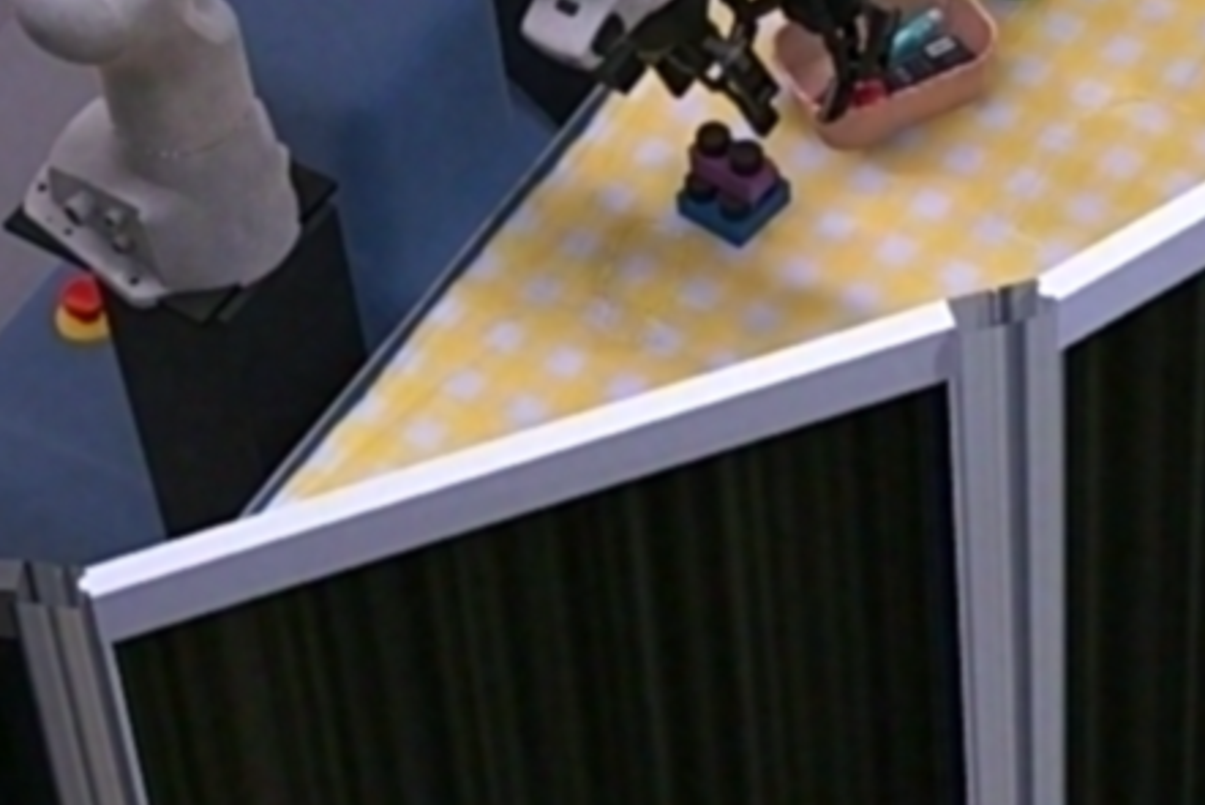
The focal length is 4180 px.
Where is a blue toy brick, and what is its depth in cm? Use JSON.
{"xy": [737, 227], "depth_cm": 319.9}
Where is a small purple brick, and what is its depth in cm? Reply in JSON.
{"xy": [740, 178], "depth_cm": 318.1}
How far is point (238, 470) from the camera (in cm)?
337.1
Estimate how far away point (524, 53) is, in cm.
365.7
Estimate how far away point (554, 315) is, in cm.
318.4
